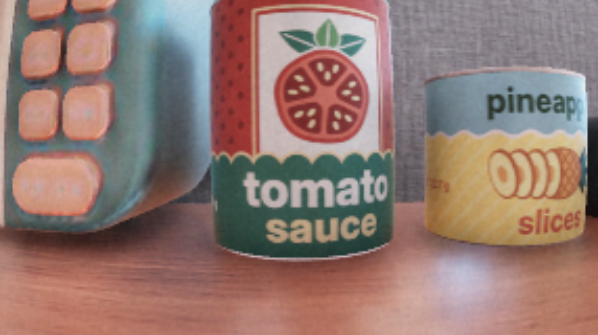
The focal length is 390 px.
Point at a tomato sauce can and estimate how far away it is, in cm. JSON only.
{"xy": [310, 172], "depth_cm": 10.8}
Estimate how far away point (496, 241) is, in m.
0.11
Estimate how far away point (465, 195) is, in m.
0.12
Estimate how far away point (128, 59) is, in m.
0.12
